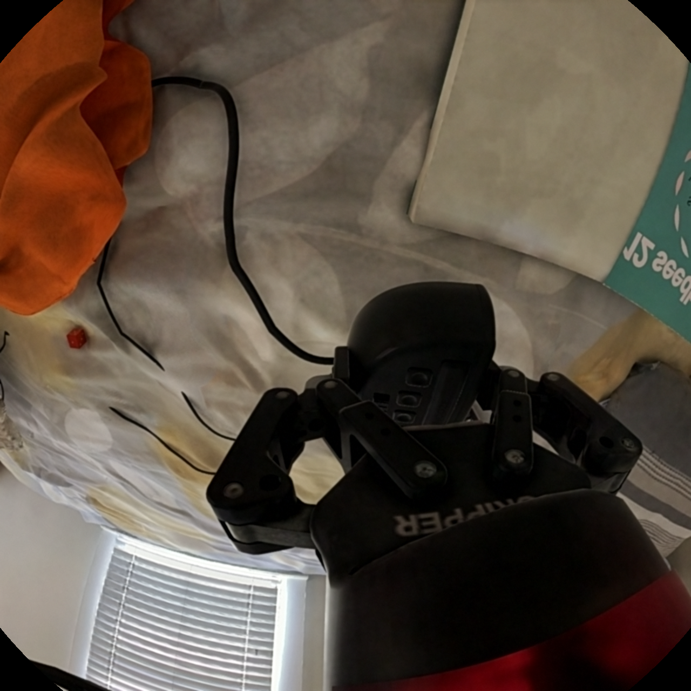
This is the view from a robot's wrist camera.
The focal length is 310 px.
Query: How much farther than the black cable near (229, 210) is the spot at (62, 343) from the camera?
Result: 0.129 m
Query: Can you tell how far the spot at (278, 49) is from the camera?
Result: 0.106 m
Query: What's the depth to the spot at (427, 516)?
Result: 0.064 m
